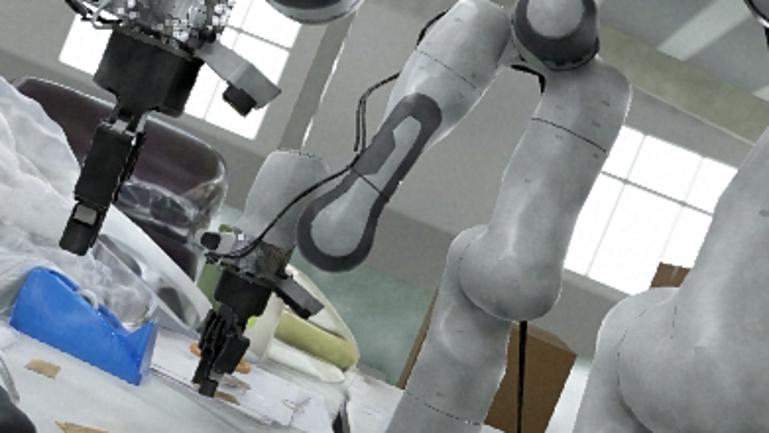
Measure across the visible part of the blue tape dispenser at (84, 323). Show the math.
True size ~ 20.9 cm
Edges: (20, 294), (153, 354)
Apparent size = sqrt((153 - 20)**2 + (354 - 294)**2) = 146 px
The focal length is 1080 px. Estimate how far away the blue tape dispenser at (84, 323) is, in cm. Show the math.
Distance = focal length * true size / apparent size = 1080 * 20.9 / 146 = 154.6 cm
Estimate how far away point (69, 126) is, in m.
2.216
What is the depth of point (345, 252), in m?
1.346
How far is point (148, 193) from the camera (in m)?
2.183
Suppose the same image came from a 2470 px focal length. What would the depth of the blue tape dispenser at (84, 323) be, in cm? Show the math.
Distance = focal length * true size / apparent size = 2470 * 20.9 / 146 = 353.6 cm
